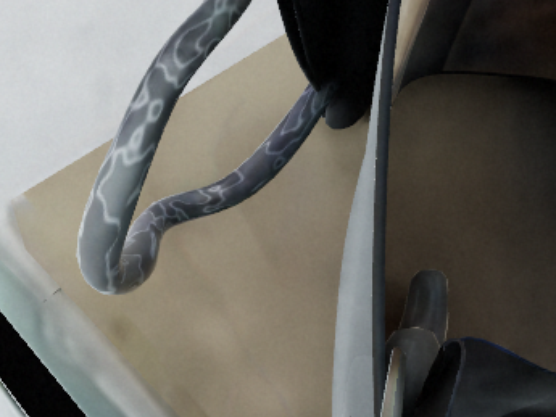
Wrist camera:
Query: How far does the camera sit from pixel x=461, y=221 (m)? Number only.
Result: 0.414
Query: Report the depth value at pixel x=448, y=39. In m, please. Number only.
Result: 0.396
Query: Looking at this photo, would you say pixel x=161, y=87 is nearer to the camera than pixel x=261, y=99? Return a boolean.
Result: true
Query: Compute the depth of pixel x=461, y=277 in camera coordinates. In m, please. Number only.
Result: 0.407
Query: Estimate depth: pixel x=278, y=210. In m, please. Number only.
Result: 0.415
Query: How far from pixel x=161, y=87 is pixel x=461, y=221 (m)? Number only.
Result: 0.200
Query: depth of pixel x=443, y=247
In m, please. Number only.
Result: 0.411
